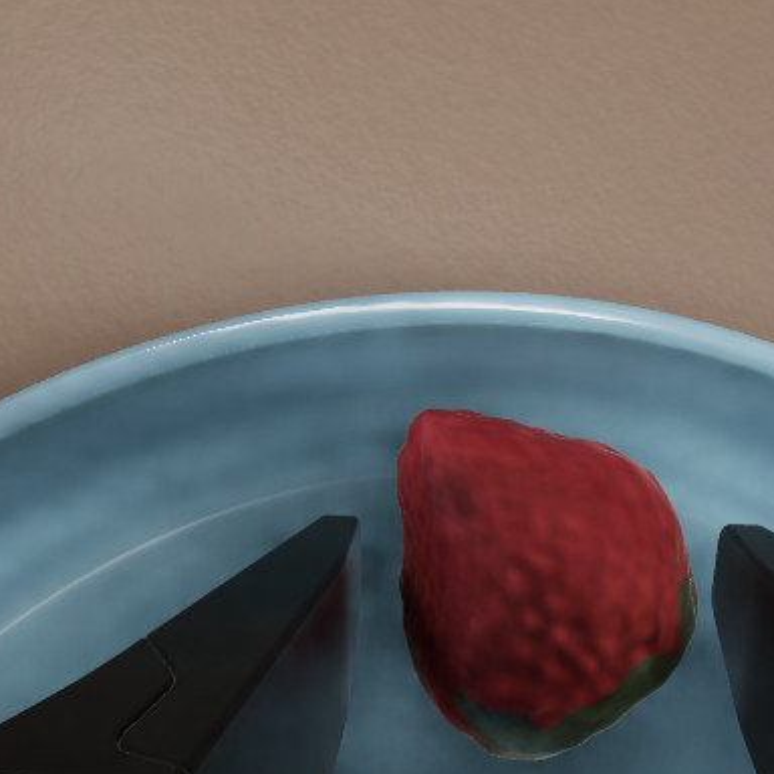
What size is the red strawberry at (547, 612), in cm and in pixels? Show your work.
True size: about 3.3 cm
Edge pixels: (547, 431), (547, 757)
Size in the image = 757 - 431 = 326 px
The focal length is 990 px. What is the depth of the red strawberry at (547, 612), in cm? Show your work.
Distance = focal length * true size / size in the image = 990 * 3.3 / 326 = 10.0 cm
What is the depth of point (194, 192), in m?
0.128
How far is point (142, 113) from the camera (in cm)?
12.8
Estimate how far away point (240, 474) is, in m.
0.115
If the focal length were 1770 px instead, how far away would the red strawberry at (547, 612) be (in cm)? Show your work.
Distance = focal length * true size / size in the image = 1770 * 3.3 / 326 = 17.9 cm
